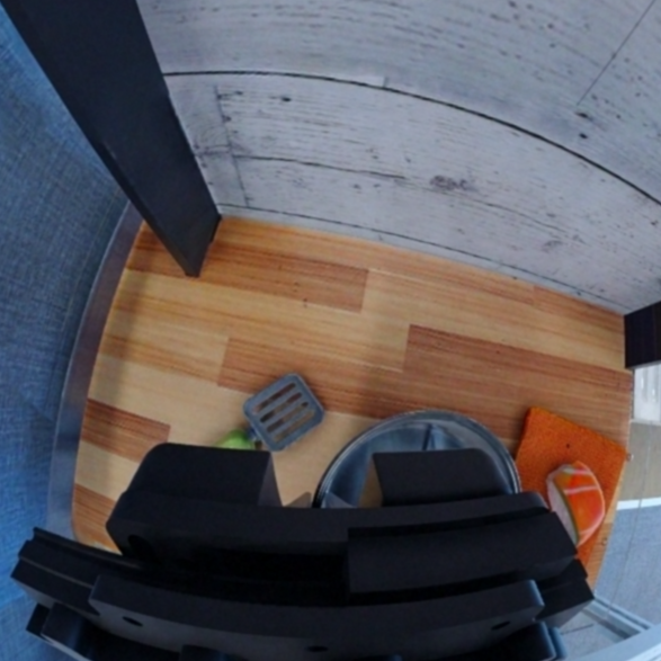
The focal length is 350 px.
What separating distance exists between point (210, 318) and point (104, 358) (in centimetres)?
8.1

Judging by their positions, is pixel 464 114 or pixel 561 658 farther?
pixel 464 114

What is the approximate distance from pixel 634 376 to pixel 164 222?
34.4 centimetres

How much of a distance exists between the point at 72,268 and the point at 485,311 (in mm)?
314

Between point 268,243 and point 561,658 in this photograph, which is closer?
point 561,658

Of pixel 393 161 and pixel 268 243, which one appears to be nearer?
pixel 393 161

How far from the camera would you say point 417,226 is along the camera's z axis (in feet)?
0.639

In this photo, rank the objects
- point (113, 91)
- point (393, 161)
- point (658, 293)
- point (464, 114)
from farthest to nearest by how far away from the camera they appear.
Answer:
point (658, 293)
point (393, 161)
point (464, 114)
point (113, 91)

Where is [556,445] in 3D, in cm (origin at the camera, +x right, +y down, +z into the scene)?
(15.0, 7.5, 18.9)

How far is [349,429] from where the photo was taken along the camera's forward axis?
0.643 feet

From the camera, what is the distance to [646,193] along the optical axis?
0.104 metres

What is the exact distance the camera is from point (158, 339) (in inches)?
8.00

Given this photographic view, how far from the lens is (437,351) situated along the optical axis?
20.8cm

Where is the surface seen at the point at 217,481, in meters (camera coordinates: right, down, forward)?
(-0.015, 0.020, 0.042)

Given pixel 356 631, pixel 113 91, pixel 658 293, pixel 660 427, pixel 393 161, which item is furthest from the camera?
pixel 660 427

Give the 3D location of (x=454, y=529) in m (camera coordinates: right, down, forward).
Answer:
(0.015, 0.024, 0.036)

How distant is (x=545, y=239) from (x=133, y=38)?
0.217 metres

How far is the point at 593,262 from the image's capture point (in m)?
0.172

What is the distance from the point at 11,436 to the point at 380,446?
261mm

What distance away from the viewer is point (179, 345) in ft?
0.666

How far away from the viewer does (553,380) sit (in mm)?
207

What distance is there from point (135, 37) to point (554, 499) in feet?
1.026

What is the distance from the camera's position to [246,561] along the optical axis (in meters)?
0.039
